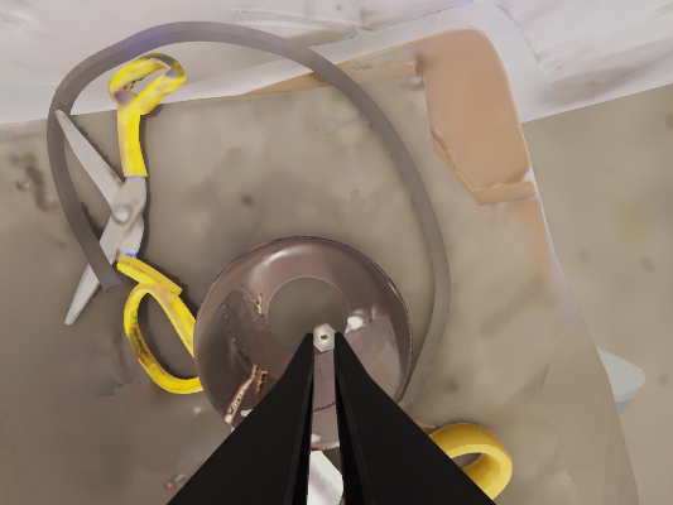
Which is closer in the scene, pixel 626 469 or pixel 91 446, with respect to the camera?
pixel 91 446

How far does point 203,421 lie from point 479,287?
0.202m

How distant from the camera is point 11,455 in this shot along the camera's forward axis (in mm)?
153

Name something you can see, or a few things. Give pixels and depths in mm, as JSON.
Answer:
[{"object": "yellow handled shears", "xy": [118, 248], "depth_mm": 143}, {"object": "small hexagonal fastener", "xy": [318, 341], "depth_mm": 103}, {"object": "dark cable", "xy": [405, 162], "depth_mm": 152}]

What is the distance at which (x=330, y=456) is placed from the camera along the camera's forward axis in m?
0.168

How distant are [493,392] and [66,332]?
28.4cm

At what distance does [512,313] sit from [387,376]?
0.317 ft

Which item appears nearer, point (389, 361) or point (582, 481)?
point (389, 361)

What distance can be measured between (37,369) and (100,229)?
0.339ft

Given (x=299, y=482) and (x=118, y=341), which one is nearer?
(x=299, y=482)

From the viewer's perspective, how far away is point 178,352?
157 mm

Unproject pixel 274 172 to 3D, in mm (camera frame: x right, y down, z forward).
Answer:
(-40, -51, 154)

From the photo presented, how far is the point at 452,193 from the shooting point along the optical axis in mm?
163

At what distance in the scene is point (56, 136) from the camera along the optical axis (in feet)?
0.449

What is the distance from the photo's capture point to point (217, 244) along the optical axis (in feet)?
0.509

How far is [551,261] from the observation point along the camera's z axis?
0.170 metres

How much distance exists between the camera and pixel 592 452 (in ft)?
0.588

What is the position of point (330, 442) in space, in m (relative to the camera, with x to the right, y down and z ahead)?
(-0.004, 0.094, 0.123)
